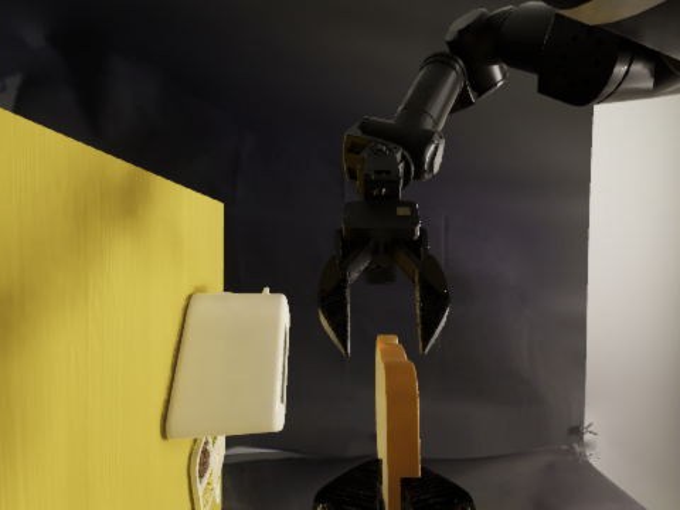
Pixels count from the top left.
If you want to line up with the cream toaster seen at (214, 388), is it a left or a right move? left
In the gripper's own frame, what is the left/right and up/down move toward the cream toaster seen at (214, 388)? left 248 mm and down 68 mm
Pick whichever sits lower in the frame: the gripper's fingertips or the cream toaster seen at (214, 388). the gripper's fingertips
